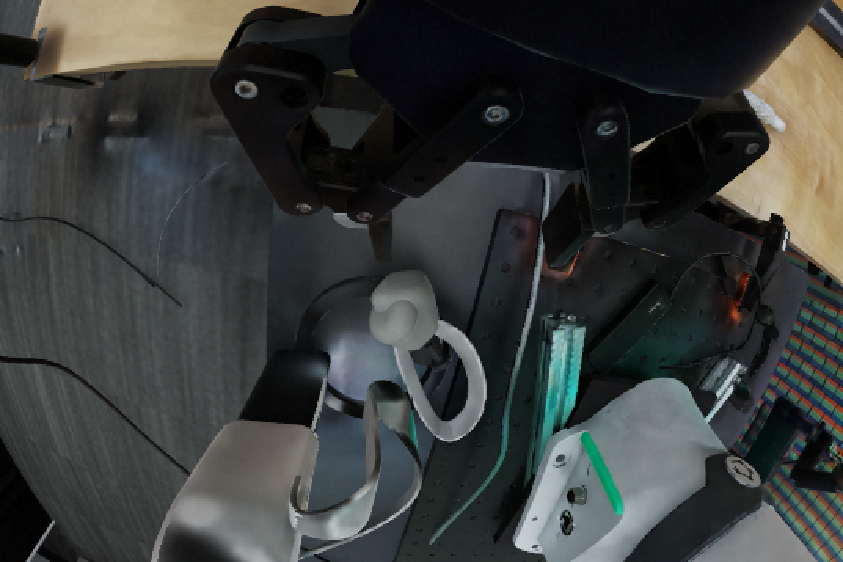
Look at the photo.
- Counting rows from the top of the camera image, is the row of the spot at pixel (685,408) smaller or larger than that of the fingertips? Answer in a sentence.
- The row number is larger for the spot at pixel (685,408).
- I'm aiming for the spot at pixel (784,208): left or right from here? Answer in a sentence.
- The lateral correction needed for the spot at pixel (784,208) is to the right.
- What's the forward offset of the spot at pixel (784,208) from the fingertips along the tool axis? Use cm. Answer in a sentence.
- In the pointing direction, the distance still to close between the jaws and the spot at pixel (784,208) is 4.8 centimeters.
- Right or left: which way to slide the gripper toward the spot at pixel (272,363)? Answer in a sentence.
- To reach the spot at pixel (272,363), the hand has to go left.
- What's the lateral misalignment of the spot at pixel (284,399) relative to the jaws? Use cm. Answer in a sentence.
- The left-right offset of the spot at pixel (284,399) with respect to the end effector is 9.7 centimeters left.
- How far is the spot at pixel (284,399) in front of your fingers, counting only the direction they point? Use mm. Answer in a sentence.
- To be level with the spot at pixel (284,399), the gripper must still advance 64 millimeters.
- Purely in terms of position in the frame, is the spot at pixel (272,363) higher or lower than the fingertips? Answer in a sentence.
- In the frame, the spot at pixel (272,363) appears lower than the fingertips.
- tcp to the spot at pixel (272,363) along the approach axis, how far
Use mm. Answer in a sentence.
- Depth-wise, along the approach, the spot at pixel (272,363) lies in front of the fingers by 96 millimeters.
